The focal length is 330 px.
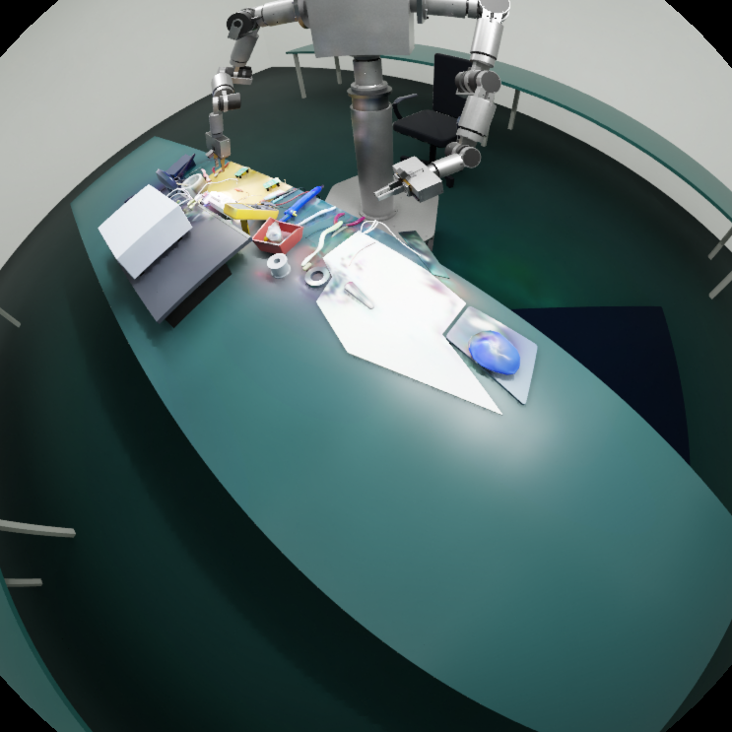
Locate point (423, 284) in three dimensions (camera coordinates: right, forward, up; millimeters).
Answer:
(153, 850, 219)

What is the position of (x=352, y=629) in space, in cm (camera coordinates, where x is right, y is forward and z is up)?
(-5.3, 105.2, -109.1)

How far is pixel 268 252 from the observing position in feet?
3.12

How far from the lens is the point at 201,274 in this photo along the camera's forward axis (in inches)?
32.66

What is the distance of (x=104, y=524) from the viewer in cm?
125.3

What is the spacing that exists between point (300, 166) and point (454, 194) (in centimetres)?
126.6

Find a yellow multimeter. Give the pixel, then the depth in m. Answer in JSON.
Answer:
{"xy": [257, 214], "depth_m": 0.938}

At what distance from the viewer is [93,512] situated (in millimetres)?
1278

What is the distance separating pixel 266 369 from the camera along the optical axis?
2.572ft

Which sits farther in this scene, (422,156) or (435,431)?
(422,156)

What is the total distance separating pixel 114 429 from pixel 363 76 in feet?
6.89

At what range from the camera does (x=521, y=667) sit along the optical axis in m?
0.45

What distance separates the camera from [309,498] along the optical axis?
65.2 centimetres

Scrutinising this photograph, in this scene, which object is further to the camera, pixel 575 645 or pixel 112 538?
pixel 112 538

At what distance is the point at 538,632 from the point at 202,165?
215.0 centimetres

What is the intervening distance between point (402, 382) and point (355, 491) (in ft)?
0.87

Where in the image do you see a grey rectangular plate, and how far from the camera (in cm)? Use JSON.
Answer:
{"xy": [468, 324], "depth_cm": 78.7}

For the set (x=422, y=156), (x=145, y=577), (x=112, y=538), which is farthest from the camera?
(x=422, y=156)

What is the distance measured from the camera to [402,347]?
0.78 metres
